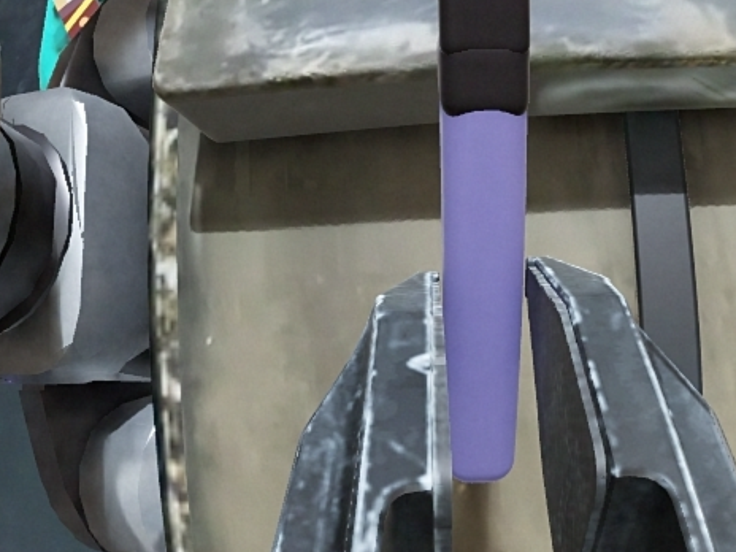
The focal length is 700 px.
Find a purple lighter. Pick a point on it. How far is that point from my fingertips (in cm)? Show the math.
Where the fingertips would meet: at (478, 273), depth ≈ 10.5 cm
Purple lighter: at (494, 253), depth ≈ 9.0 cm
Forward = object depth - fingertip depth = 9.0 - 10.5 = -1.5 cm
Right of the fingertips ≈ 0.0 cm
Down from the fingertips ≈ -0.5 cm
Straight-line distance = √(forward² + right² + down²) = √((-1.5)² + 0.0² + (-0.5)²) = 1.6 cm
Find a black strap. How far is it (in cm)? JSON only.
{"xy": [657, 140], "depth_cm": 18.4}
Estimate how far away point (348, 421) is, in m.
0.068
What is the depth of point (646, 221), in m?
0.178
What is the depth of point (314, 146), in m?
0.205
